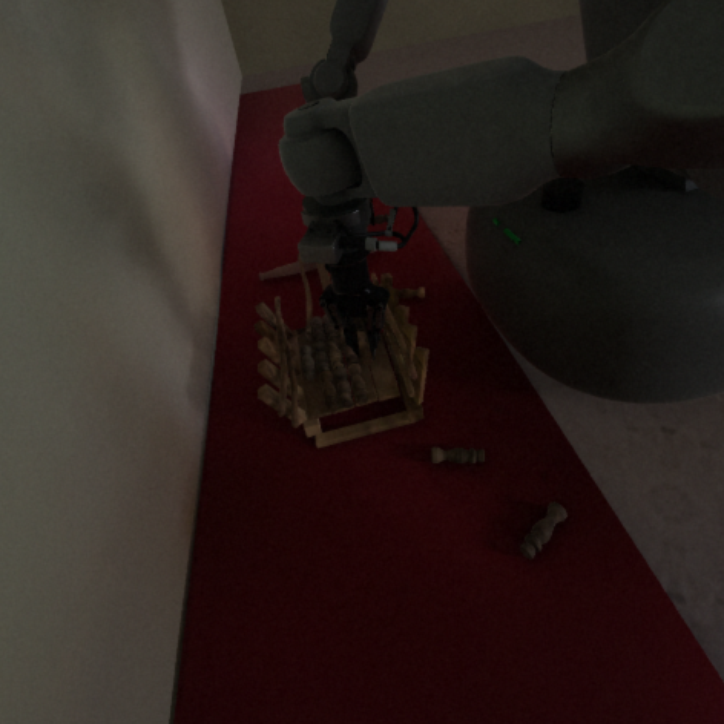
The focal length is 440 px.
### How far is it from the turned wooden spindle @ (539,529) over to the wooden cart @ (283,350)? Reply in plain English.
From the turned wooden spindle @ (539,529) to the wooden cart @ (283,350) it is 17.8 inches.

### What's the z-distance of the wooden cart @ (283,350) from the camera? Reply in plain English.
The wooden cart @ (283,350) has a depth from the camera of 28.9 inches.

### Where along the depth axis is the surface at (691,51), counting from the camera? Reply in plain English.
The camera sees the surface at (691,51) at a depth of 7.7 inches.

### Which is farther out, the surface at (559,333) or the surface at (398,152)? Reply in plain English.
Between the surface at (559,333) and the surface at (398,152), the object deeper in the scene is the surface at (559,333).

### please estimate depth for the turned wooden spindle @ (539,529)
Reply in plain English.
The estimated depth of the turned wooden spindle @ (539,529) from the camera is 21.8 inches.

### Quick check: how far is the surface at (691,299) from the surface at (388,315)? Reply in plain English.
The estimated distance from the surface at (388,315) to the surface at (691,299) is 16.7 inches.

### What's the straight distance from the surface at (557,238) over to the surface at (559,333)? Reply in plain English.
The surface at (559,333) lies at a distance from the surface at (557,238) of about 5.2 inches.

